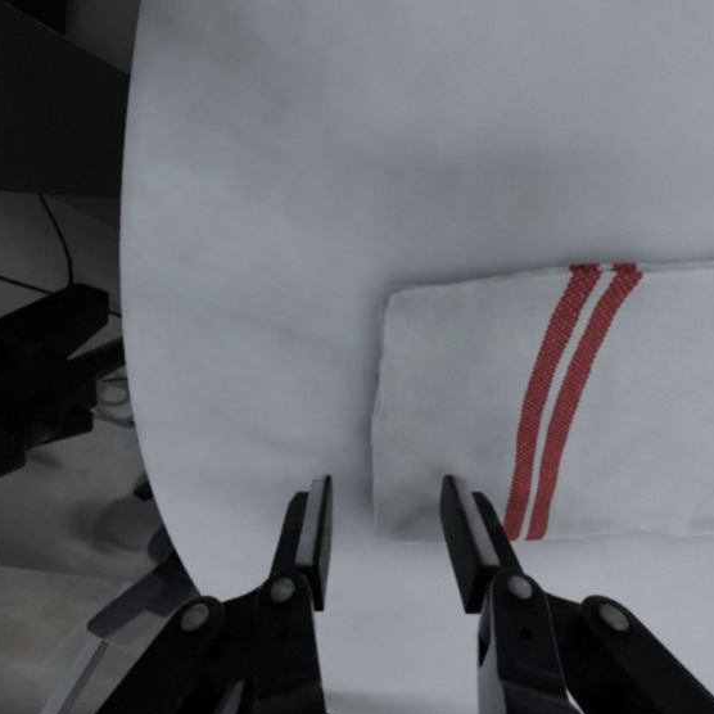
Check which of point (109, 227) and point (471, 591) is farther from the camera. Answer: point (109, 227)
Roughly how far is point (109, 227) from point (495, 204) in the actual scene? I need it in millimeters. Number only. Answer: 995
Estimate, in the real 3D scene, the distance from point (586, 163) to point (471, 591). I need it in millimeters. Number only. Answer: 137
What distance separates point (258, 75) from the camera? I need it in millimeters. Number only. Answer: 109
